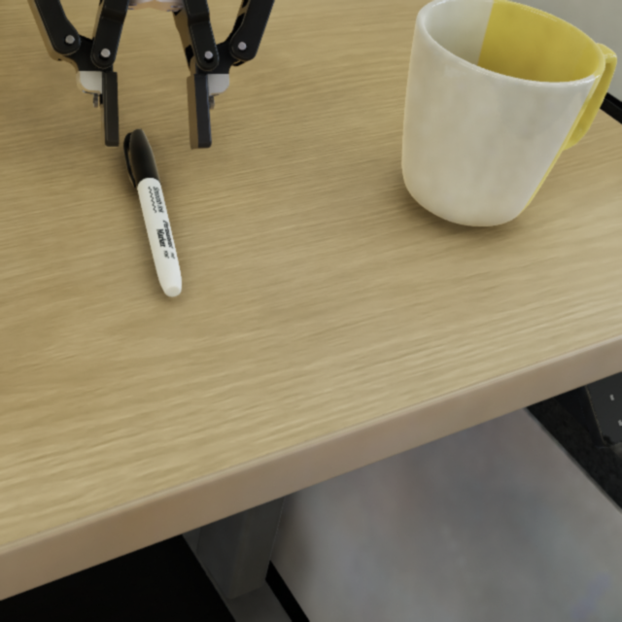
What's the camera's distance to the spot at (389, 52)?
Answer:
0.761 meters
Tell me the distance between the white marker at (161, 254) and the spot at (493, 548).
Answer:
0.512 meters
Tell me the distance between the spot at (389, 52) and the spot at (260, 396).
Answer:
0.370 meters
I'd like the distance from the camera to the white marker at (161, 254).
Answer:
0.518 meters
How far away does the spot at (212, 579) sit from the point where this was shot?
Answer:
1.274 meters
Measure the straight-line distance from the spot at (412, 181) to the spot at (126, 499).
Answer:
0.263 meters
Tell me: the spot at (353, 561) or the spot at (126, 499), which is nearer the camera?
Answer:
the spot at (126, 499)
